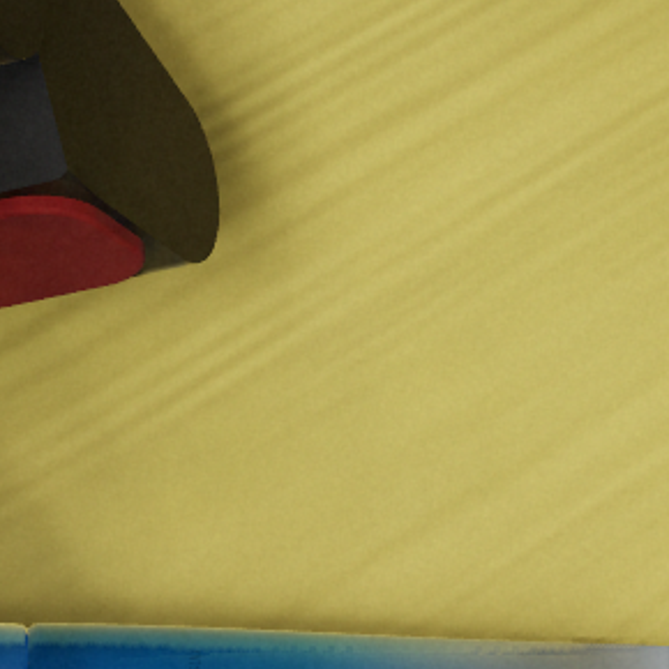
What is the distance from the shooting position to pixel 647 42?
23.67 inches

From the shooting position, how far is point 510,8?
602mm

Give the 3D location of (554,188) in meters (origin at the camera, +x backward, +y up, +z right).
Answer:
(-0.589, 0.023, 0.035)

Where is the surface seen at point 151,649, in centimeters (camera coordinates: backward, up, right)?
(-52.3, -4.5, -2.6)

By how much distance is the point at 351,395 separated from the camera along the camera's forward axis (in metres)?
0.571

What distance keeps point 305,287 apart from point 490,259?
0.030m

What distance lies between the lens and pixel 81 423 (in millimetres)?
566

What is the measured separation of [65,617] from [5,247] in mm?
86

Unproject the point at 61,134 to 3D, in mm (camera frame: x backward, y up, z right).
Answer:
(-472, 25, -35)

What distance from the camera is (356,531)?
1.844ft

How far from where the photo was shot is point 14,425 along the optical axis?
56.6 cm

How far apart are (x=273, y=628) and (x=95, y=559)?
0.095 ft

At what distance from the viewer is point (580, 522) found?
565 millimetres

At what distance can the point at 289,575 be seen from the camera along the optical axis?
0.558m

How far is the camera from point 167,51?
59.5 cm

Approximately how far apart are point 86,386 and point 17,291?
0.226 feet

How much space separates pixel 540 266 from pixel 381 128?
34 millimetres

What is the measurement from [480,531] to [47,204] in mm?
115
